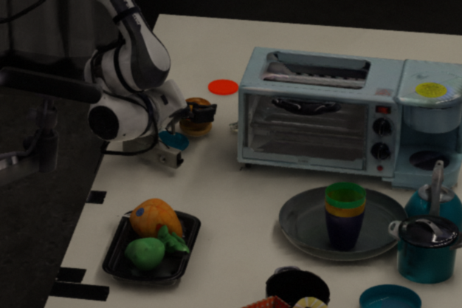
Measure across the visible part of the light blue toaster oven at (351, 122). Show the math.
True size ≈ 24.9 cm
Edges: (347, 173), (358, 56)
Apparent size = sqrt((358 - 347)^2 + (173 - 56)^2) = 118 px
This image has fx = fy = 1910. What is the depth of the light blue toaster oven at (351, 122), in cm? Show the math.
Depth = focal length * true size / apparent size = 1910 * 24.9 / 118 = 403.0 cm
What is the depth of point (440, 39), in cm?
445.5
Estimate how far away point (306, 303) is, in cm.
328.0
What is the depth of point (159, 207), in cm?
360.1
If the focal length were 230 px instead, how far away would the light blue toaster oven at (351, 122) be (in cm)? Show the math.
Depth = focal length * true size / apparent size = 230 * 24.9 / 118 = 48.5 cm
